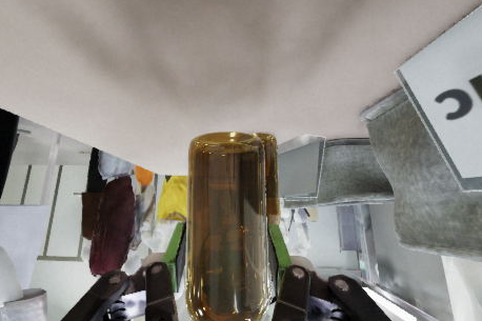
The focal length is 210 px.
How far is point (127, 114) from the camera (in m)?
0.212
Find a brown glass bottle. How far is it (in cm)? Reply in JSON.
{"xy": [224, 261], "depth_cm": 11.3}
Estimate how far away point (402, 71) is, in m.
0.129
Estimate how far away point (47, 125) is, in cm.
24.9
